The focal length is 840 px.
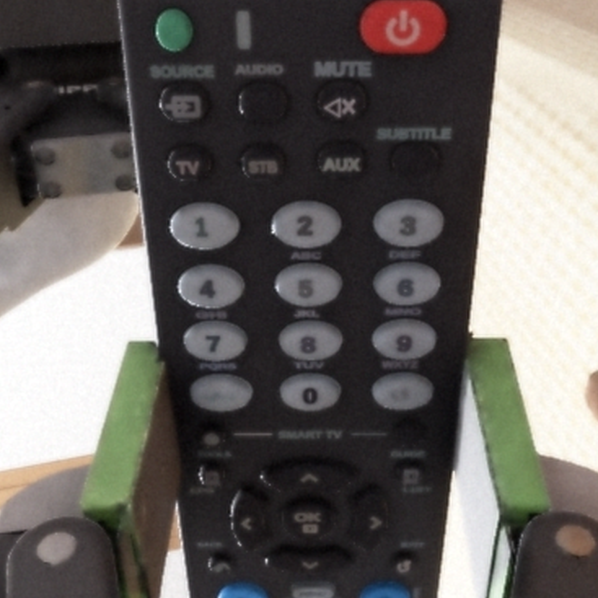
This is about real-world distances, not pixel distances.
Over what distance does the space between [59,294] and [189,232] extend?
6.467 feet

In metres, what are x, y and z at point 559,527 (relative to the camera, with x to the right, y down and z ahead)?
(0.031, 0.027, 0.100)

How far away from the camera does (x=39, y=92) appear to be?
10.81 inches

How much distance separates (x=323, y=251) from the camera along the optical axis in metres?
0.120

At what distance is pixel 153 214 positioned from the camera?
11.7 centimetres

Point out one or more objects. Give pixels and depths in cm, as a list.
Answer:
- remote control [292,375]: 13.2 cm

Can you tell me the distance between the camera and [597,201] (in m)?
0.548

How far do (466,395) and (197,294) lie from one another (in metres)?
0.043

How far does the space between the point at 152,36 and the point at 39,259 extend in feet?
1.248

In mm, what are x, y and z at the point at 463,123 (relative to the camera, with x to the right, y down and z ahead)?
(22, -23, 110)

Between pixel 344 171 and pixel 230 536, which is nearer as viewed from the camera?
pixel 344 171

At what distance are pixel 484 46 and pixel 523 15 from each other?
828mm

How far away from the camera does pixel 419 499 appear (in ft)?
0.478

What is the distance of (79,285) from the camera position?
2012 millimetres

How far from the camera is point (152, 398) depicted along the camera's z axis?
0.123 meters

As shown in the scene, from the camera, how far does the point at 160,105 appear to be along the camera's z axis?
10.8cm

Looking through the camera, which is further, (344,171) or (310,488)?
(310,488)
